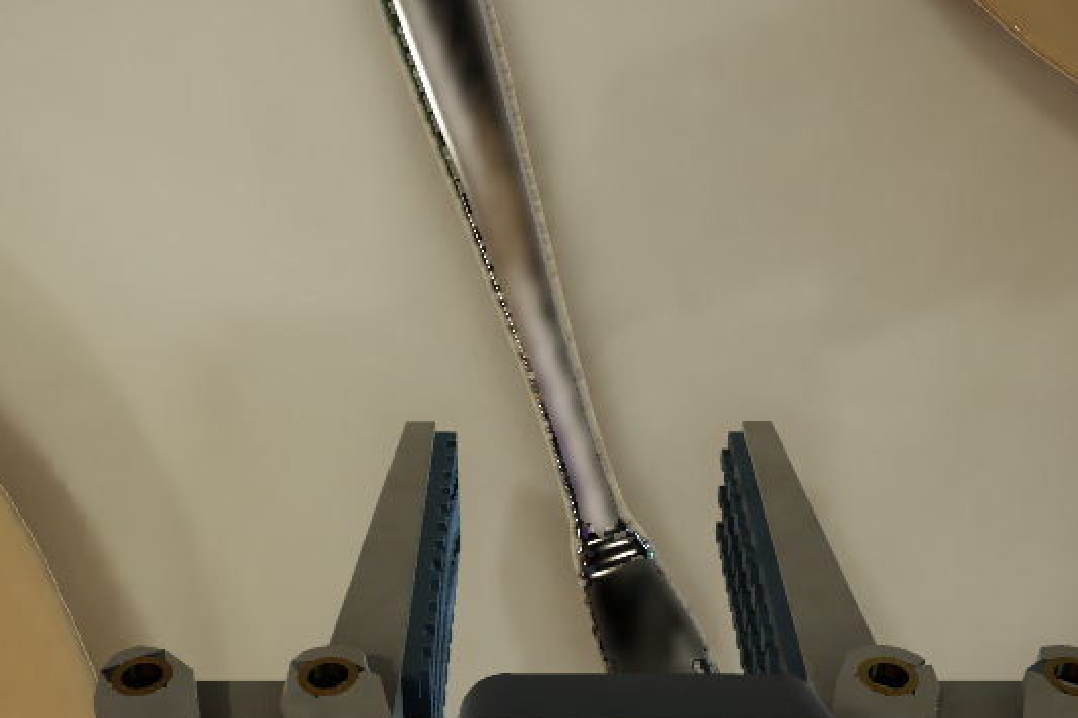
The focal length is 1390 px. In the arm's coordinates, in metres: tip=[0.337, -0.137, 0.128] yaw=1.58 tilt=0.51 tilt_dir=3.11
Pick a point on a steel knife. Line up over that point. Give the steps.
Steel knife: pixel (487, 184)
Going straight down, the gripper lands at: (576, 479)
Error right in the image ~ -0.015 m
Error up in the image ~ 0.050 m
Image right, in the arm's axes = (cos(yaw), sin(yaw)) = (cos(1.58), sin(1.58)) = (-0.009, 1.000)
Image up, in the arm's axes = (-sin(yaw), cos(yaw)) = (-1.000, -0.009)
Move = error right * image right + error up * image up = -0.015 * (-0.009, 1.000) + 0.050 * (-1.000, -0.009) = (-0.050, -0.015) m
New position = tip + move = (0.337, -0.137) + (-0.050, -0.015) = (0.287, -0.152) m
Distance to move = sqrt((-0.050)**2 + (-0.015)**2) = 0.052 m
Lined up to begin with (within 0.02 m)? 0.052 >= 0.02, so no
